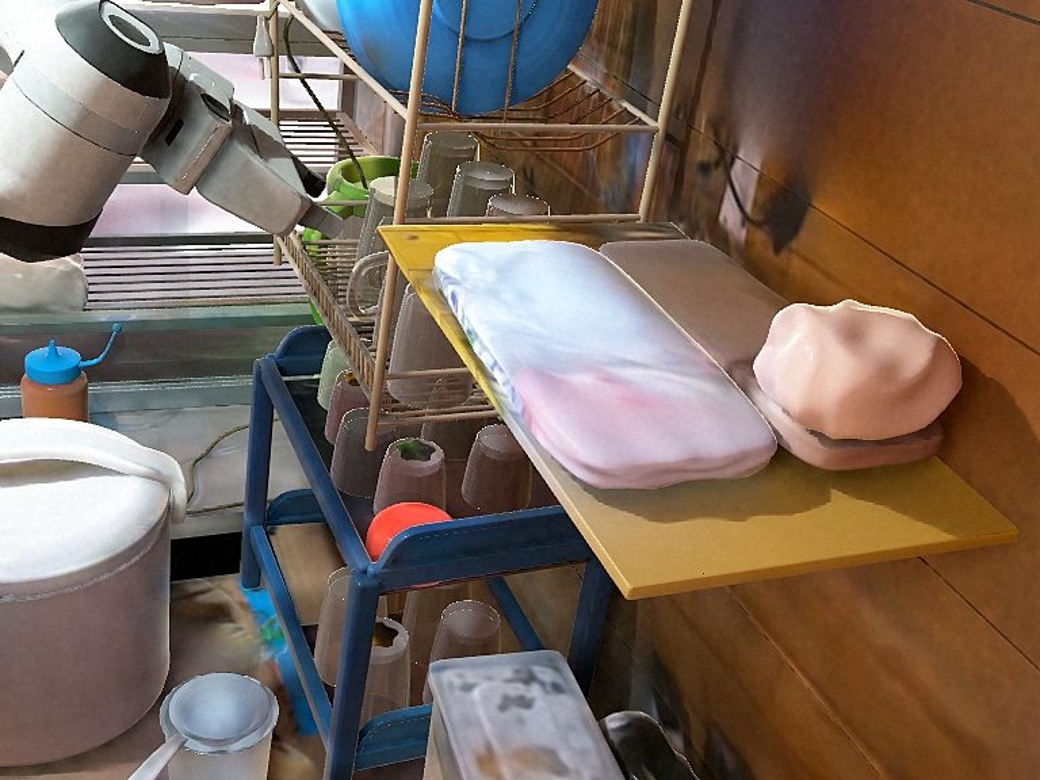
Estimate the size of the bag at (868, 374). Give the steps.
Actual size ≈ 10.5 cm
Endpoints: (760, 350), (955, 394)
Size in pixels = √((955 − 760)² + (394 − 350)²) = 200 px
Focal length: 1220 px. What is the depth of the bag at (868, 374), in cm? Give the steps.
Distance from the camera = focal length × actual size ÷ size in pixels = 1220 × 10.5 ÷ 200 = 64.0 cm
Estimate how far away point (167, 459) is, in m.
1.154
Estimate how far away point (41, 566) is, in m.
1.011
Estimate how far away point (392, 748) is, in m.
1.082
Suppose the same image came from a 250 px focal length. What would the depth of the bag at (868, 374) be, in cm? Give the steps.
Distance from the camera = focal length × actual size ÷ size in pixels = 250 × 10.5 ÷ 200 = 13.1 cm
